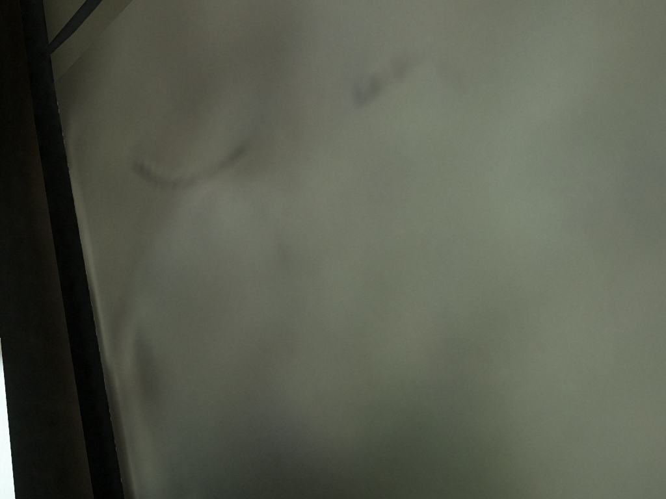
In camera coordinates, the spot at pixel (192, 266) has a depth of two hundred one centimetres.
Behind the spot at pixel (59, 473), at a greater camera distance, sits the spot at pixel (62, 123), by thirty-three centimetres.
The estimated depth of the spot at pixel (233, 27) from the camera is one hundred ninety-nine centimetres.
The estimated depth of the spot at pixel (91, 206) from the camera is two hundred thirty-two centimetres.
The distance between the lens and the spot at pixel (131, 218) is two hundred nineteen centimetres.
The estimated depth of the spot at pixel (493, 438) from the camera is one hundred forty-three centimetres.
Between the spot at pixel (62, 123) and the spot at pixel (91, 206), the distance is thirty centimetres.
